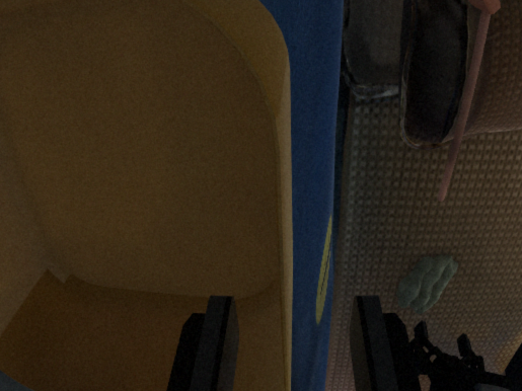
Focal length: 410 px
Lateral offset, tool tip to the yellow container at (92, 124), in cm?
Left: 10.0 centimeters.
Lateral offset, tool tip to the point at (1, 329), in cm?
Left: 17.3 centimeters.
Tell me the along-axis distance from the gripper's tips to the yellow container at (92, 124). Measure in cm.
Approximately 9.9 centimeters.
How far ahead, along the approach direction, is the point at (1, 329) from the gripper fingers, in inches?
Approximately 1.6 inches.
